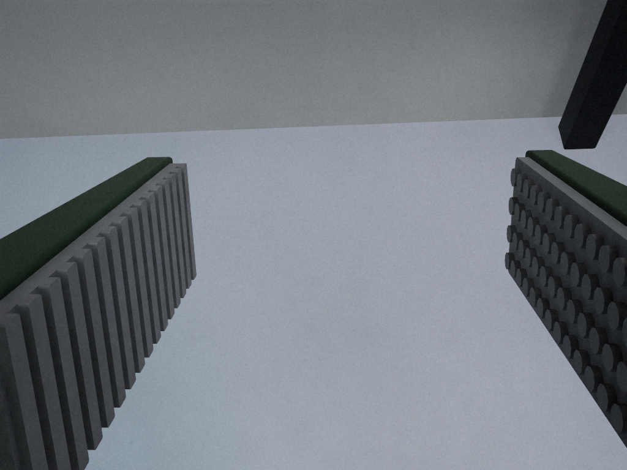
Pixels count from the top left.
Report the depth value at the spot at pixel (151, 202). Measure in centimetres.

9.4 centimetres.

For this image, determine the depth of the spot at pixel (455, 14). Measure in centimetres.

88.3 centimetres.

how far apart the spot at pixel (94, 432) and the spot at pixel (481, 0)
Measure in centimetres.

89.5 centimetres.

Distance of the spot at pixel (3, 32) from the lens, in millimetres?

911 millimetres.

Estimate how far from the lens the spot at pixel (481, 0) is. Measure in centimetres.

86.2 centimetres.

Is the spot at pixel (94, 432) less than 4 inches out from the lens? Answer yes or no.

Yes.

